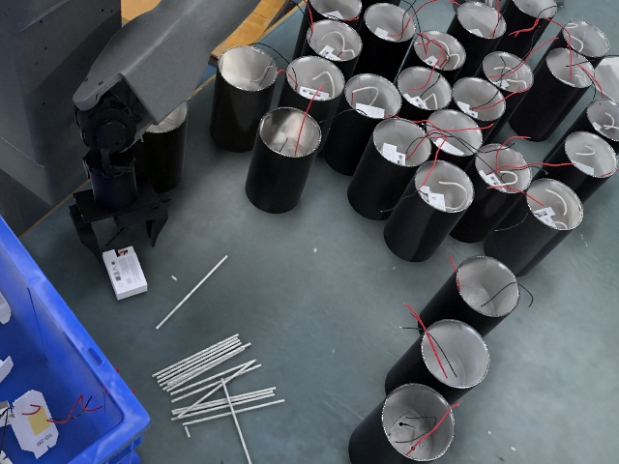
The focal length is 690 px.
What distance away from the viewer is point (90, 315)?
0.981m

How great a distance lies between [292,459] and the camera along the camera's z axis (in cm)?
93.7

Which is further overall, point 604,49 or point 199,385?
point 604,49

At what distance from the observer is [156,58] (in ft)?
2.780

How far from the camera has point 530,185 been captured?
1070mm

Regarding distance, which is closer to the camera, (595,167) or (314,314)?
(314,314)

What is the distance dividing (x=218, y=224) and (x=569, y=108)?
2.222ft

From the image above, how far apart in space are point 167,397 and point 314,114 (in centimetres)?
48.4

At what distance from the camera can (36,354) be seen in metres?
0.931

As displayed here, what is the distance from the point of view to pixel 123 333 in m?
0.978

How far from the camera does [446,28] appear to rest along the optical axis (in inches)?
57.49

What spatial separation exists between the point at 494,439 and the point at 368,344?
0.228m

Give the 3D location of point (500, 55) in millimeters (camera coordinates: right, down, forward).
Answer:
(338, -312, 1222)

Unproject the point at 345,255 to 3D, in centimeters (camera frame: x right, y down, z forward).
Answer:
(5.9, 3.8, 112.1)

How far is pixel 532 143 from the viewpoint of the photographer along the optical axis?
133.9cm

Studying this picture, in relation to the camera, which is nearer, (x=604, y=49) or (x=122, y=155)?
(x=122, y=155)

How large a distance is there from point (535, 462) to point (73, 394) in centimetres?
65.9

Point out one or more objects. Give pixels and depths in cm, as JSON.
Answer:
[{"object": "black container", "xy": [486, 304], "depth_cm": 104.4}, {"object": "white box", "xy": [130, 275], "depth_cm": 100.2}]
